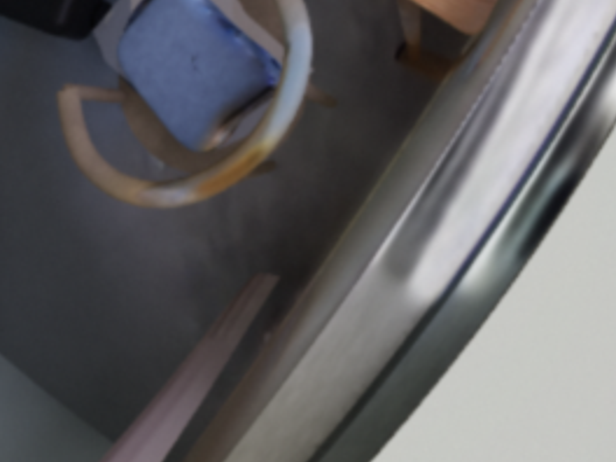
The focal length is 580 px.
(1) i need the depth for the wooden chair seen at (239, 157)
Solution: 919 mm.
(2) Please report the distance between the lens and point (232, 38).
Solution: 1092 mm.
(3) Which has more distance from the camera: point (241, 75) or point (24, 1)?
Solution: Point (24, 1).
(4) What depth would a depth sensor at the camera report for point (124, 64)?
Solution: 1118 mm.
